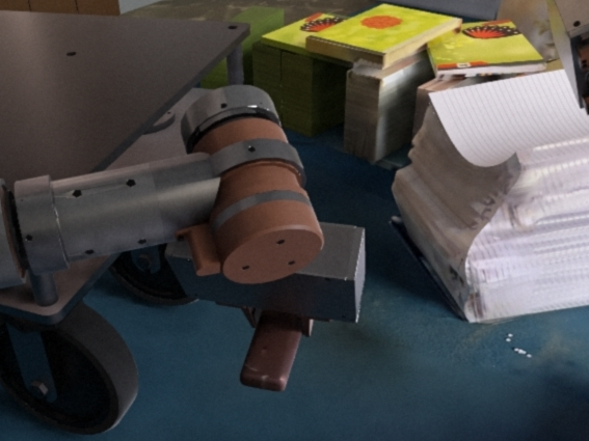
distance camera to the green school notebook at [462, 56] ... 132 centimeters
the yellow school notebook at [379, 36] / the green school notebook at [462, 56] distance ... 14 centimeters
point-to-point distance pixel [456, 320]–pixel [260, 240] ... 70 centimeters
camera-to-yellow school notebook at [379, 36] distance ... 134 centimeters
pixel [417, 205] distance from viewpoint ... 106 centimeters
